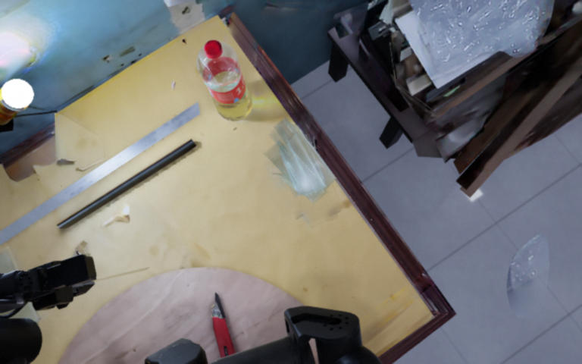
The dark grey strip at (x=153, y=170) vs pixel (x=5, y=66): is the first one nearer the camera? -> nope
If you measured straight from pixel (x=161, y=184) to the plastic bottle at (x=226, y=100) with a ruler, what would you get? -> 0.260m
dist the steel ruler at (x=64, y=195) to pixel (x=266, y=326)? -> 0.548m
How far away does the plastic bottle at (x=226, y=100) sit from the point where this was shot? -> 1.135m
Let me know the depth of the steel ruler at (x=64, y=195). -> 1.224m
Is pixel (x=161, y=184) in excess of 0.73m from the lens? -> yep
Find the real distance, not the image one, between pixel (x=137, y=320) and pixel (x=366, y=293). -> 0.503m
